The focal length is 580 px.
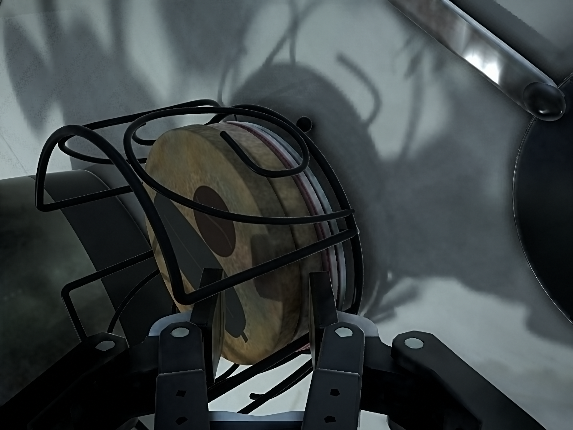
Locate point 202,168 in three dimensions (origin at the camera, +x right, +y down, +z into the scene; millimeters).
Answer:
(-32, -18, 217)

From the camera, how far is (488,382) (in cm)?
14.0

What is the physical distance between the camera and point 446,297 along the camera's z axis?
0.642 feet

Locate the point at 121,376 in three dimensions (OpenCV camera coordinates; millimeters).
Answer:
(-44, 43, 153)

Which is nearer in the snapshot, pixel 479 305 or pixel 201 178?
pixel 479 305

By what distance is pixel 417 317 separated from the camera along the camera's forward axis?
209 millimetres

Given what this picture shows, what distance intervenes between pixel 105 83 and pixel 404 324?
0.24m

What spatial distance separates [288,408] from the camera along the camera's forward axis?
0.30 metres

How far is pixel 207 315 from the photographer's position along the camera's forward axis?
0.568 ft

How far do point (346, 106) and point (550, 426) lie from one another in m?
0.12

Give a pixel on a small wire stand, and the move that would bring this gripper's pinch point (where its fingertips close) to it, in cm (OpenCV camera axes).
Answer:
[249, 274], offset (-0.5, -0.9, -3.0)

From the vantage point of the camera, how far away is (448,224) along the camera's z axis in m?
0.19

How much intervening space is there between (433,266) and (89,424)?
0.386ft

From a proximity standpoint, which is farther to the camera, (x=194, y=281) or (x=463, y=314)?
(x=194, y=281)

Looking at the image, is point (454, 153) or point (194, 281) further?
point (194, 281)

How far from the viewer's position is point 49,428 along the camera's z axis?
5.26 inches

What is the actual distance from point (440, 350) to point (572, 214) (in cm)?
4.9

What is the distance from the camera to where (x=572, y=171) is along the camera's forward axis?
0.482ft
